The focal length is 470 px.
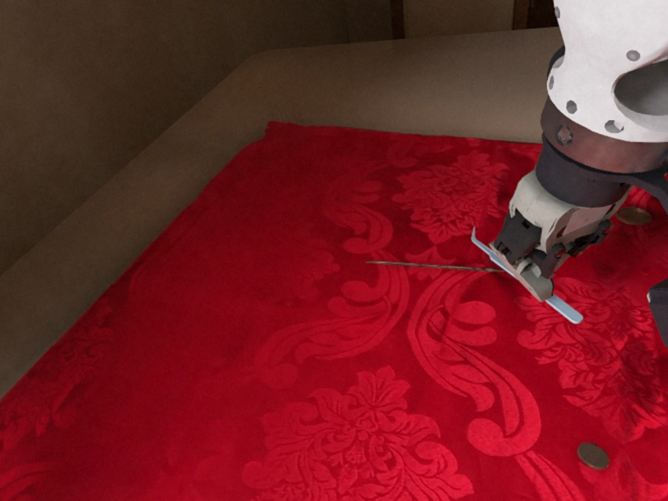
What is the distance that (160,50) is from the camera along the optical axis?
1220 millimetres

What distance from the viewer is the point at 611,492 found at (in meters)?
0.315

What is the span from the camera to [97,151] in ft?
3.423

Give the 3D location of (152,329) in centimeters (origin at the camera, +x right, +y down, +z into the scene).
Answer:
(-19.7, 8.5, 50.4)

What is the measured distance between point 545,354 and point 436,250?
168 mm

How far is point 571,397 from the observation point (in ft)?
1.218

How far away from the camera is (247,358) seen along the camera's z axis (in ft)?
1.494

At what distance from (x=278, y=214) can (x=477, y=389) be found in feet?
1.170

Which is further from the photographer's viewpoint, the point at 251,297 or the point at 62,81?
the point at 62,81

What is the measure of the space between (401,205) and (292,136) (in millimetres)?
287

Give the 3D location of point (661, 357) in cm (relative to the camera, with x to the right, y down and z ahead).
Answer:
(27.0, 8.8, 38.3)

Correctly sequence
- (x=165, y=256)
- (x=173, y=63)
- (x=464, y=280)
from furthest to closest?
(x=173, y=63) → (x=165, y=256) → (x=464, y=280)

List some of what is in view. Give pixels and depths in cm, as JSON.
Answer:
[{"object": "dark flat round disc", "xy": [588, 452], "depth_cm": 33.1}]

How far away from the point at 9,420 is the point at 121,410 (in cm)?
11.2

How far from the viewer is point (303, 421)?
39.2cm

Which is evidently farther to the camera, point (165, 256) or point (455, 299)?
point (165, 256)

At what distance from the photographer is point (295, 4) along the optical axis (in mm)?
2015

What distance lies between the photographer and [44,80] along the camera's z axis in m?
0.910
